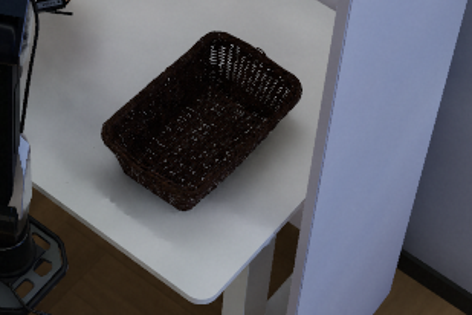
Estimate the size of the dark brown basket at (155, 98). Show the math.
Physical size ~ 29.3 cm
Opposite edges: (133, 179), (268, 56)
Size in the image = sqrt((268 - 133)**2 + (179 - 56)**2) = 183 px
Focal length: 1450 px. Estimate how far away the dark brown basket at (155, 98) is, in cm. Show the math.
Distance from the camera = focal length * physical size / size in the image = 1450 * 29.3 / 183 = 232.2 cm
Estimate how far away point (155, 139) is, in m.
2.322
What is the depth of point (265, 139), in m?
2.337
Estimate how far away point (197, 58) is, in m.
2.346
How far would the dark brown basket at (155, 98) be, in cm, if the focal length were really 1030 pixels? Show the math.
Distance from the camera = focal length * physical size / size in the image = 1030 * 29.3 / 183 = 164.9 cm
